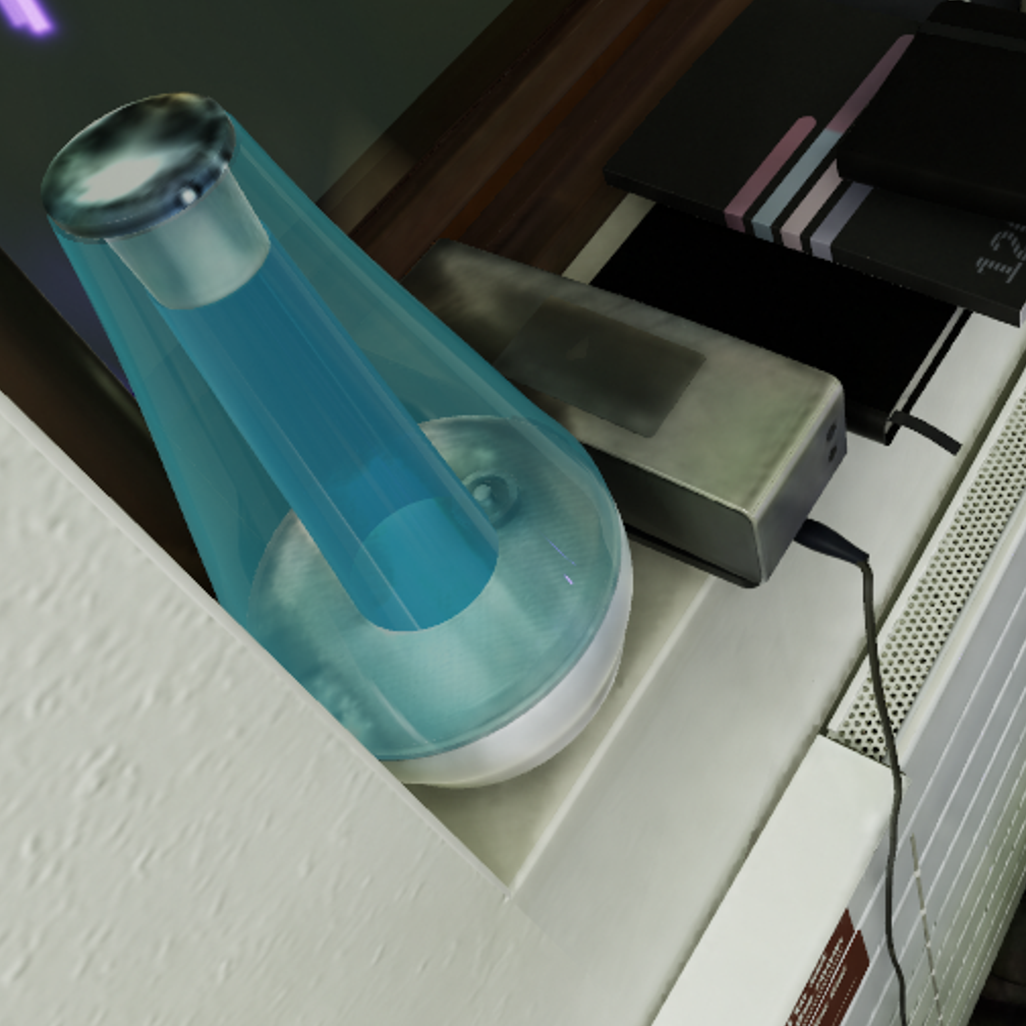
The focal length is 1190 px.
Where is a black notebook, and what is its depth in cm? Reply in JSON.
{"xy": [715, 149], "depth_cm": 50.6}
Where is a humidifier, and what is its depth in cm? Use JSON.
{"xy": [310, 477], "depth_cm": 27.4}
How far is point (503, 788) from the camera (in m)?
0.385
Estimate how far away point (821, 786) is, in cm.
54.3
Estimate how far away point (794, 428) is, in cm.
37.2
